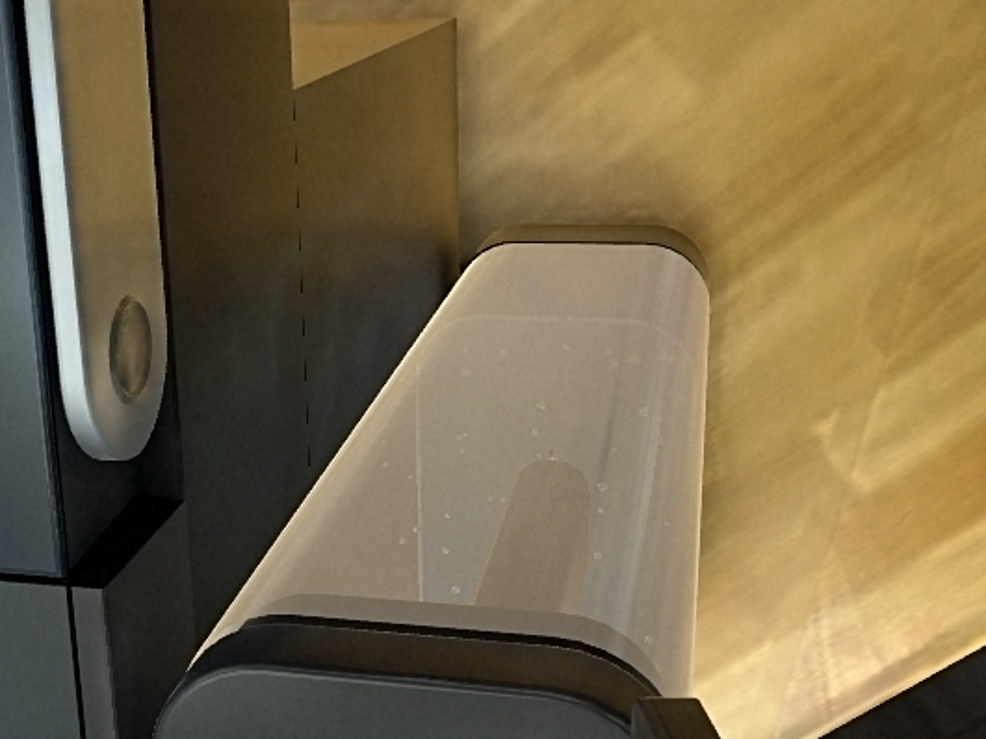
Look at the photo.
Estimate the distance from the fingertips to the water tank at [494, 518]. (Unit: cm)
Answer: Approx. 9.3 cm
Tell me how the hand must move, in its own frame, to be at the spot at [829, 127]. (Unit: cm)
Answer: Right 17.4 cm / up 3.5 cm / forward 30.6 cm
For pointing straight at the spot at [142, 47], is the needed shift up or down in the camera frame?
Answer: Up
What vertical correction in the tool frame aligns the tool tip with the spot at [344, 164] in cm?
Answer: Up 3.9 cm
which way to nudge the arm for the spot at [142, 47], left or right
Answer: Left
